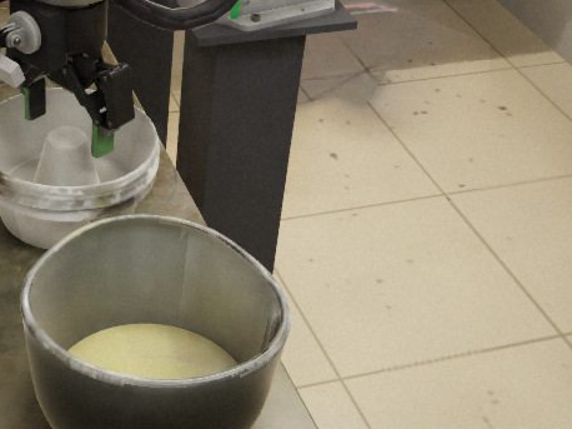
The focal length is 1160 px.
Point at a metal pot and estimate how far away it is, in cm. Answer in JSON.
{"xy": [169, 322], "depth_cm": 108.8}
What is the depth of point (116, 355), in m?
1.052
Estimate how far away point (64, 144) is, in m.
1.170
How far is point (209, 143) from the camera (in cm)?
172.4
